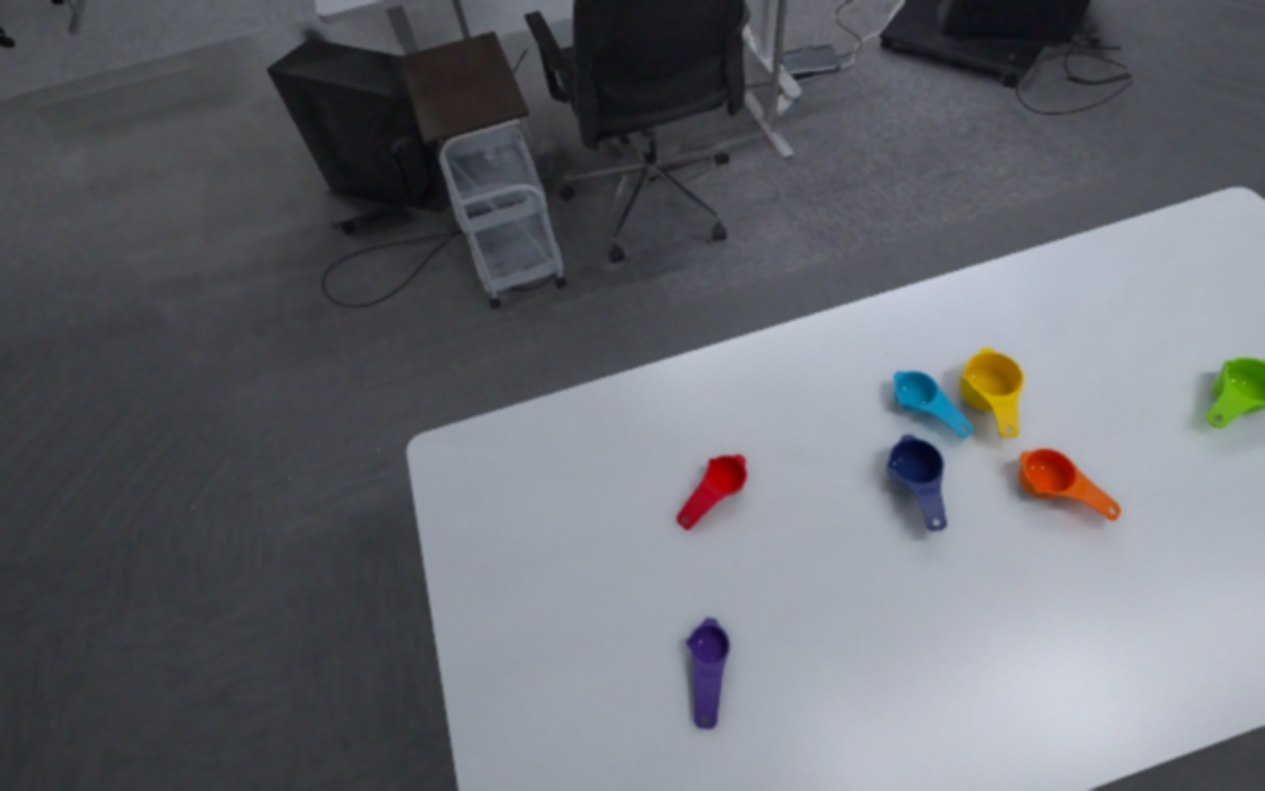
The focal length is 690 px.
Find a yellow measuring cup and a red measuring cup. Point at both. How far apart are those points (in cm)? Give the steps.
Yellow measuring cup: at (989, 374), depth ≈ 111.3 cm
Red measuring cup: at (724, 471), depth ≈ 106.9 cm
Offset across the image ≈ 45.7 cm
Depth offset = 111.3 - 106.9 = 4.4 cm
Straight-line distance = √(offset across the image² + depth offset²) = √(45.7² + 4.4²) = 45.9 cm
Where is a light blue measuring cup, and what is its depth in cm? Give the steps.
Location: (920, 386)
Edge pixels: (895, 382), (964, 415)
Size in pixels = √((964 - 895)² + (415 - 382)²) = 76 px
Physical size ≈ 11.3 cm
Distance from the camera = focal length · physical size / size in pixels = 690 · 11.3 / 76 = 102.6 cm
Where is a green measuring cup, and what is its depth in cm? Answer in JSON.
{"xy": [1246, 374], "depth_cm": 106.5}
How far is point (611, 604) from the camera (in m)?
0.985
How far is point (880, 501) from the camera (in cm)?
102.7
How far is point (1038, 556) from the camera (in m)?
0.964
